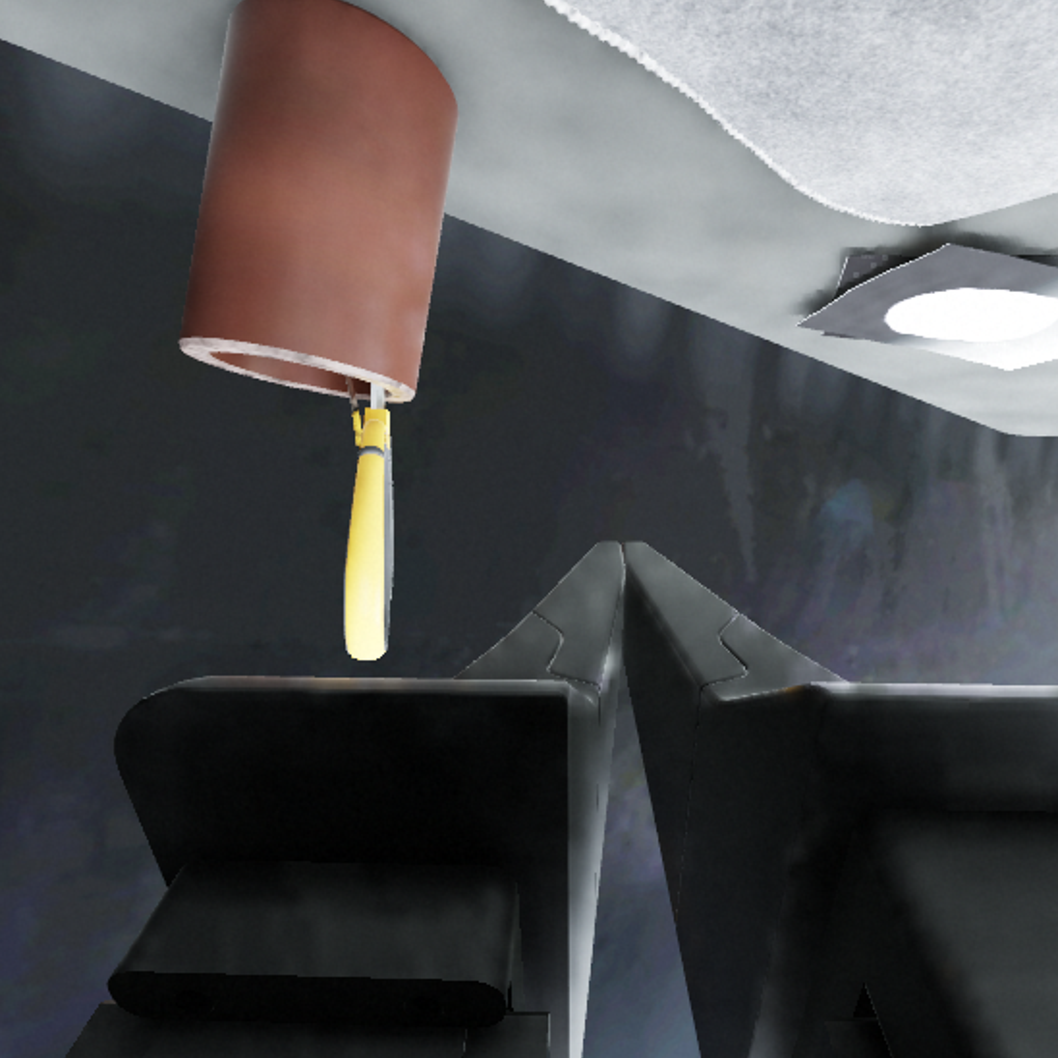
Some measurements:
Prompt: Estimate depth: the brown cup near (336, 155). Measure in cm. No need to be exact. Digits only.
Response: 19

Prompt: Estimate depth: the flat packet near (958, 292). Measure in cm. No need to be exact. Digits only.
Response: 30

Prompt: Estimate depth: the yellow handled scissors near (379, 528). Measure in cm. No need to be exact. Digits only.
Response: 20

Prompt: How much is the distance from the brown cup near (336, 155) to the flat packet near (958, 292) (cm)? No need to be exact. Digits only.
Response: 29

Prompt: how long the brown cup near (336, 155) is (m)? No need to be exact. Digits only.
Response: 0.13

